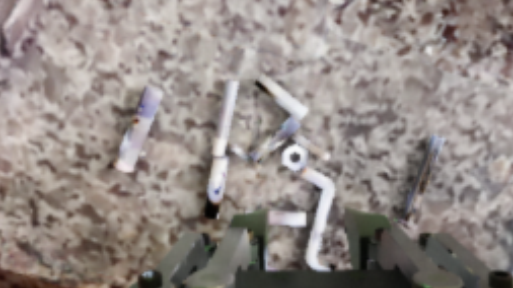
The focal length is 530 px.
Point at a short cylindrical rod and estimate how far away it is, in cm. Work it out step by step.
Pixel: (132, 132)
Opposite edges: (121, 169), (154, 87)
Span in the image = sqrt((154 - 121)^2 + (169 - 87)^2) = 88 px
Real span: about 4.5 cm
Depth = focal length * real span / span in the image = 530 * 4.5 / 88 = 27.1 cm
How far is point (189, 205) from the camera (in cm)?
28.0
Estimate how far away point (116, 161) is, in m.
0.268
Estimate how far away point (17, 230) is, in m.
0.283
